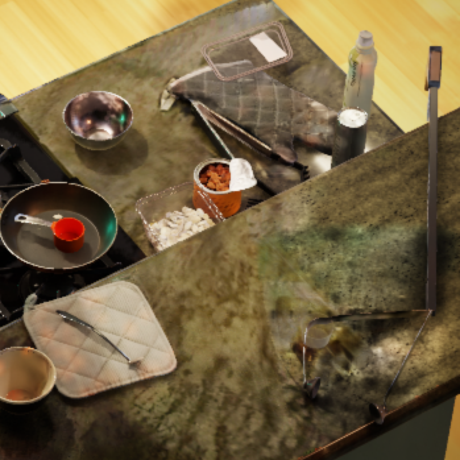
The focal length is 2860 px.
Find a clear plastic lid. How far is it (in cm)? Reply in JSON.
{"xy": [258, 54], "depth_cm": 523.9}
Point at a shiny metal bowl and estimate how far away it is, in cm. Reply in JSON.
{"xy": [96, 127], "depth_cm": 513.8}
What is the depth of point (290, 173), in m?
5.067
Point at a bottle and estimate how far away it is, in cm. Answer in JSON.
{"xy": [355, 88], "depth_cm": 508.2}
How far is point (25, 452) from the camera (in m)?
4.427
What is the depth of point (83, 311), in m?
4.608
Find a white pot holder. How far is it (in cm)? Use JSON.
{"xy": [137, 322], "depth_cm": 459.6}
